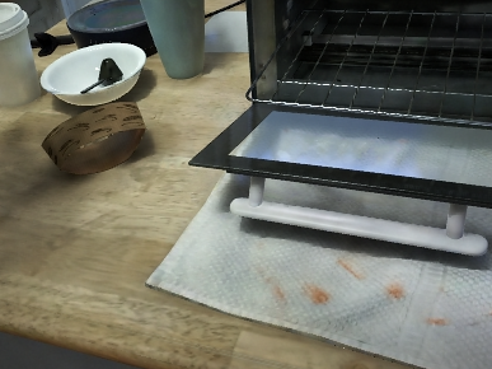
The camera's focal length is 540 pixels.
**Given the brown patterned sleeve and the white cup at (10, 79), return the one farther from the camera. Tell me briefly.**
The white cup, it's more distant.

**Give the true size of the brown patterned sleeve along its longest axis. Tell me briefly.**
around 0.104 meters

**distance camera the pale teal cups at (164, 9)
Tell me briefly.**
It's roughly 0.672 meters from the lens.

